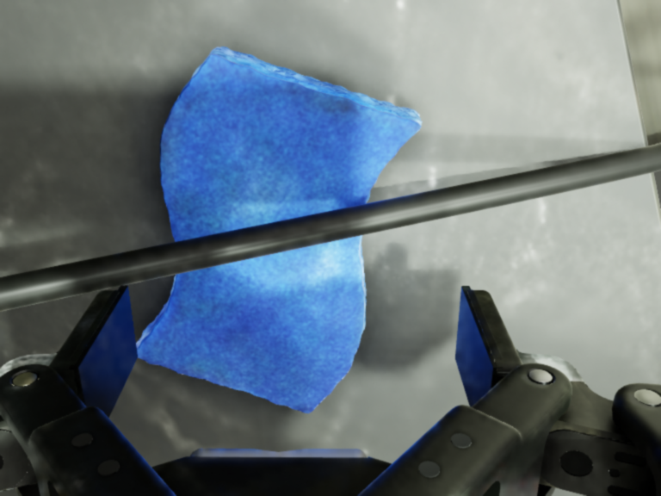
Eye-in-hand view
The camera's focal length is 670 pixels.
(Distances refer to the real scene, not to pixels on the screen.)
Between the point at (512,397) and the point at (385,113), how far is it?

Around 10.6 centimeters

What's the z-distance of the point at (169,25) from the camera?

Around 21.3 centimeters

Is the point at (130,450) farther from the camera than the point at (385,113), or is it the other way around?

The point at (385,113)

